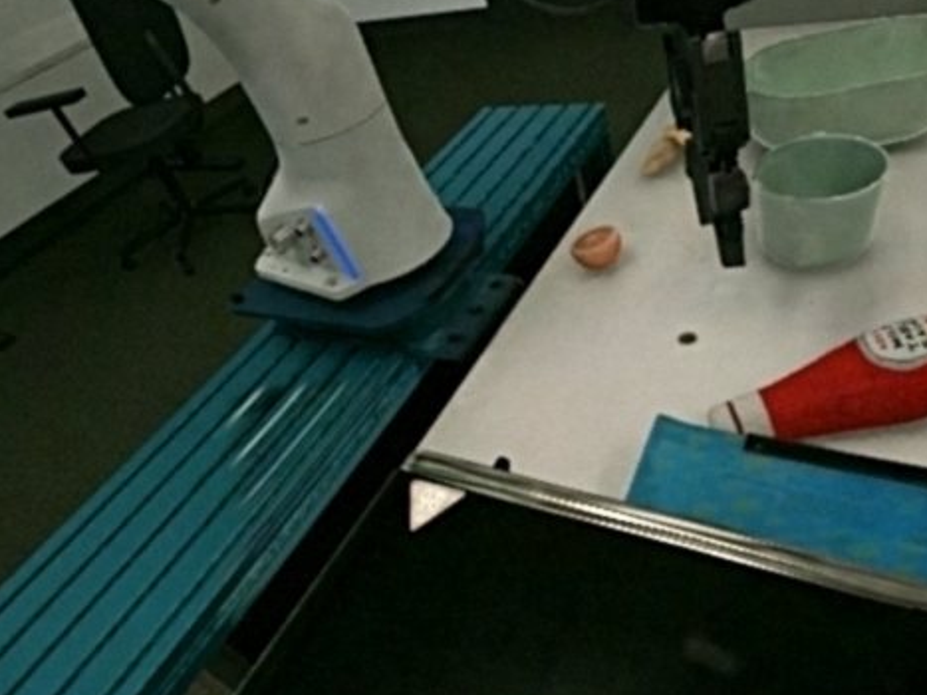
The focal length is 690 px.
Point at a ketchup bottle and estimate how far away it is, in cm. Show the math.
Pixel: (896, 360)
Opposite edges: (844, 343), (869, 428)
Size in pixels = sqrt((869 - 844)^2 + (428 - 343)^2) = 89 px
Actual size: about 6.7 cm
Depth = focal length * actual size / size in pixels = 690 * 6.7 / 89 = 51.9 cm
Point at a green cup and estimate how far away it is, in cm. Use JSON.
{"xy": [838, 211], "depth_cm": 63.4}
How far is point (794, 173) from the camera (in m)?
0.74
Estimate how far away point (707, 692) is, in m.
0.24
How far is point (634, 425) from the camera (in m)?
0.60
